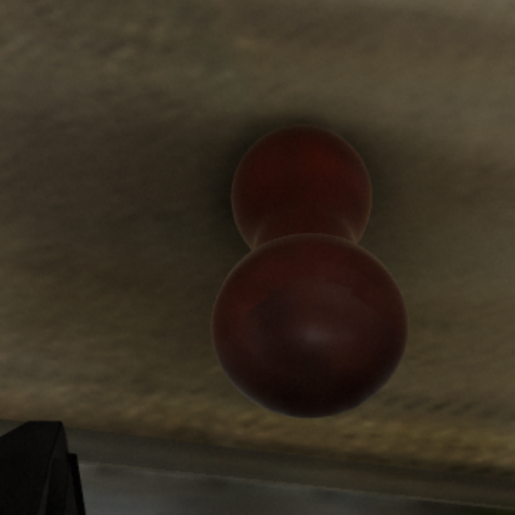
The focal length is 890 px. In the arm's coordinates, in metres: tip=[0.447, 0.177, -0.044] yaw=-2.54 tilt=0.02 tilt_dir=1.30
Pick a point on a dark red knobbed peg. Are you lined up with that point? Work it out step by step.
Dark red knobbed peg: pixel (309, 185)
Spot straight below the gripper: (297, 394)
Offset right in the picture ≈ 0.003 m
Offset up in the picture ≈ 0.013 m
Picture right, in the arm's axes = (cos(yaw), sin(yaw)) = (cos(-2.54), sin(-2.54)) = (-0.824, -0.566)
Picture up, in the arm's axes = (-sin(yaw), cos(yaw)) = (0.566, -0.824)
Move = offset right × picture right + offset up × picture up = 0.003 × (-0.824, -0.566) + 0.013 × (0.566, -0.824) = (0.005, -0.012) m
Goal = tip + move = (0.447, 0.177) + (0.005, -0.012) = (0.452, 0.165) m
Distance to move = √(0.005² + (-0.012)²) = 0.013 m
Lined up (within 0.02 m)? 0.013 < 0.02, so yes
